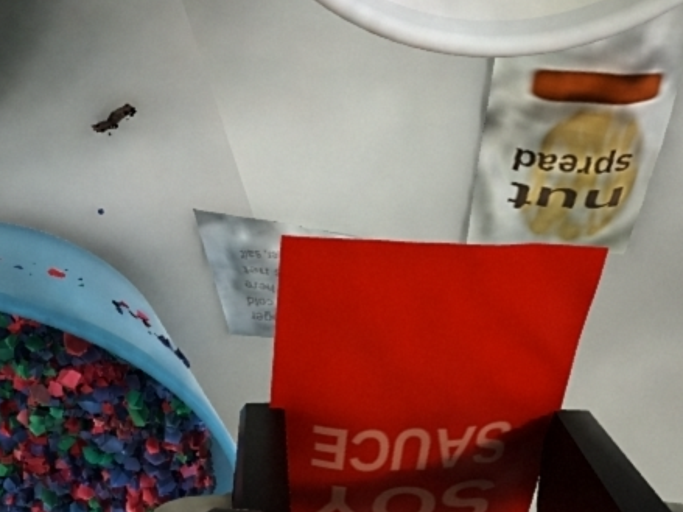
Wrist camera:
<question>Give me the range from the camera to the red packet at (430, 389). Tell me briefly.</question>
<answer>6.1 inches or so.</answer>
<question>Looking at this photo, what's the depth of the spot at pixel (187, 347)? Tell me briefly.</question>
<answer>Close to 13.5 inches.</answer>
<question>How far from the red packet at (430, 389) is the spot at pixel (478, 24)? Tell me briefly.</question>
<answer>Roughly 2.2 inches in a straight line.</answer>
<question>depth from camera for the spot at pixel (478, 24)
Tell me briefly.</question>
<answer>Estimated at 6.0 inches.</answer>
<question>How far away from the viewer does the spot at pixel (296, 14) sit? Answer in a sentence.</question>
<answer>The camera is 10.6 inches from the spot at pixel (296, 14).</answer>
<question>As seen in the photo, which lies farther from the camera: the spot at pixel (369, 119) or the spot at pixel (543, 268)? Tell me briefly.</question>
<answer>Looks like the spot at pixel (369, 119).</answer>
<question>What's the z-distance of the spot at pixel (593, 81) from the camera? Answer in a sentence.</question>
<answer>That's 11.0 inches.</answer>
